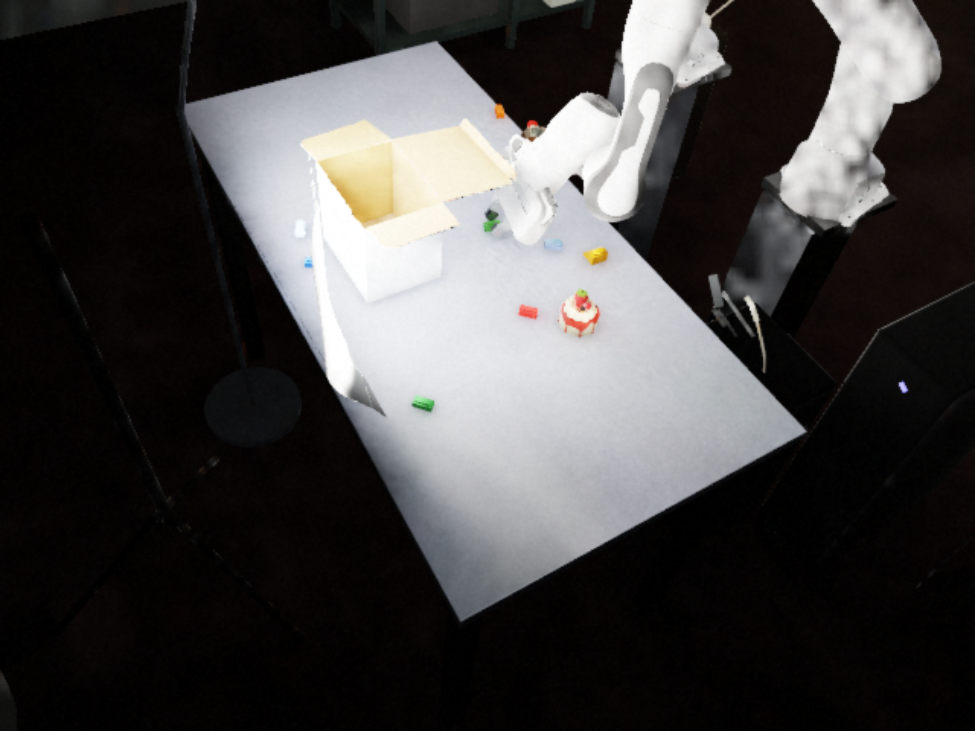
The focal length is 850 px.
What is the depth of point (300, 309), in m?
1.40
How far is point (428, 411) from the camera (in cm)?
129.1
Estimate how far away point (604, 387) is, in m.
1.34
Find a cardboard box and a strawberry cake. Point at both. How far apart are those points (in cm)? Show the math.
Cardboard box: at (378, 215), depth: about 154.2 cm
Strawberry cake: at (575, 309), depth: about 138.4 cm
Gap in the image plane: about 38.7 cm
Depth gap = 154.2 - 138.4 = 15.8 cm
Straight-line distance = sqrt(gap in the image plane^2 + depth gap^2) = sqrt(38.7^2 + 15.8^2) = 41.8 cm
